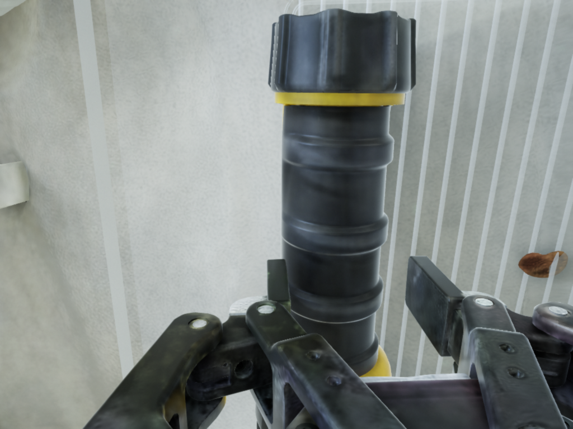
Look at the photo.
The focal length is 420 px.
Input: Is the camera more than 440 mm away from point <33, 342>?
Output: no
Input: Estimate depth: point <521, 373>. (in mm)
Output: 86
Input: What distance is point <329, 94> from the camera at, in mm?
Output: 139
